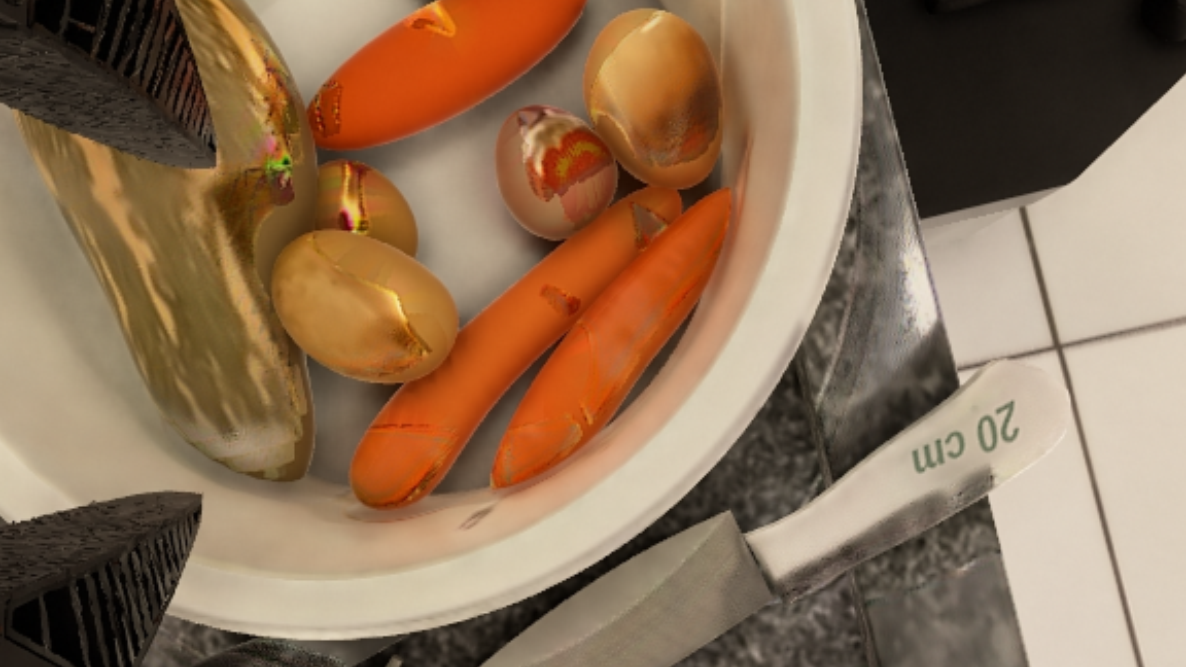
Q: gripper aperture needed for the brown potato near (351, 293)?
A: 1.6 inches
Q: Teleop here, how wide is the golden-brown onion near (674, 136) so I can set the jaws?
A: 1.6 inches
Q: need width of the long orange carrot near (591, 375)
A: 1.0 inches
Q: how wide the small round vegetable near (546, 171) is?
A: 1.6 inches
